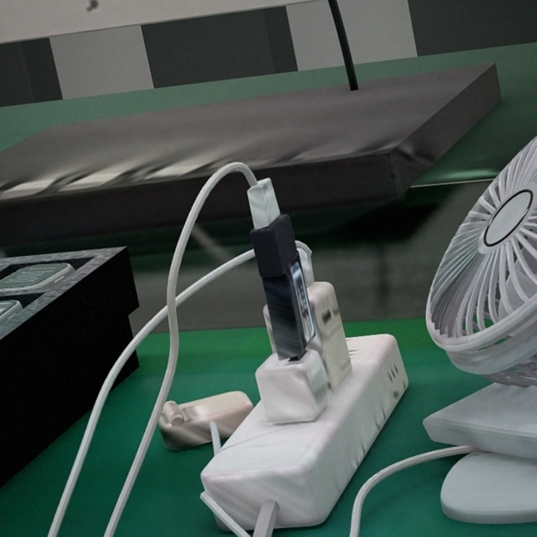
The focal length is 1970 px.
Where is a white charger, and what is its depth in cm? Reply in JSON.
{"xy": [289, 400], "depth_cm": 95.8}
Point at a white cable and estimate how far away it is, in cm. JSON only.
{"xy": [168, 375], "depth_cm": 91.6}
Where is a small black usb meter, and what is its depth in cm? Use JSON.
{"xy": [280, 235], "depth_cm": 94.2}
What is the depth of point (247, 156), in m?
1.594
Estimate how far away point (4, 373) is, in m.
1.045
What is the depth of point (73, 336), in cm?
112.0
